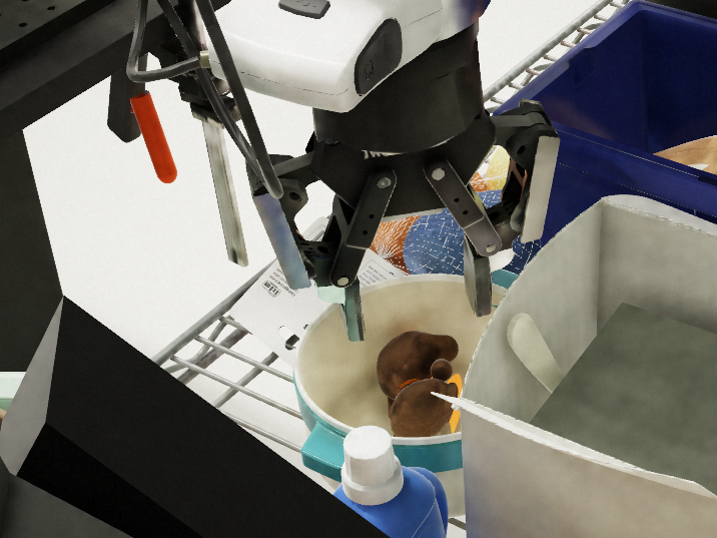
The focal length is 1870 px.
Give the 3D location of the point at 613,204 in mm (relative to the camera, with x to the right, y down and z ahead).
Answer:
(115, -29, 843)

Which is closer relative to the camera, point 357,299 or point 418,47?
point 418,47

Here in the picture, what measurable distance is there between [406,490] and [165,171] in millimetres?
648

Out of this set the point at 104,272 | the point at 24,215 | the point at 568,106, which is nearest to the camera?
the point at 568,106

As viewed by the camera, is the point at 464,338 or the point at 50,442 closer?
the point at 50,442

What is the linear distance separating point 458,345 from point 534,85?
5.48 inches

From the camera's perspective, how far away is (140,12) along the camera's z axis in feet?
2.792

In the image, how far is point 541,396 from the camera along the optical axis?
0.854 m

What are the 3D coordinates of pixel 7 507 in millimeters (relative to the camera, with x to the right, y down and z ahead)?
(-94, 64, 502)

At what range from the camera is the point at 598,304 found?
87.7cm

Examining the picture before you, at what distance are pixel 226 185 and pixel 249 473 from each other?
77.4cm

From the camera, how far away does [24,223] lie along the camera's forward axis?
1324 millimetres

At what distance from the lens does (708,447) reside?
2.522 ft

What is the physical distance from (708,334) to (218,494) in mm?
343

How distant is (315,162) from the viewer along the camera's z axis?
0.827 meters

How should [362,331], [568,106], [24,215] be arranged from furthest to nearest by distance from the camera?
[24,215] → [568,106] → [362,331]

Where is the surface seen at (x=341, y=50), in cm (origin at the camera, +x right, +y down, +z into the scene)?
(-0.6, -8.4, 71.9)

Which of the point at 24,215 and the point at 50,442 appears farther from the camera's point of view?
the point at 24,215

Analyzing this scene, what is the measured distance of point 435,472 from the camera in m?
0.854

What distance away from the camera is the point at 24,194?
4.315ft

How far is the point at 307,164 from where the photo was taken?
2.725 ft

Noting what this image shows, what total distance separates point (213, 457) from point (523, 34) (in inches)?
86.96

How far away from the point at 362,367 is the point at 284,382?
117.5cm
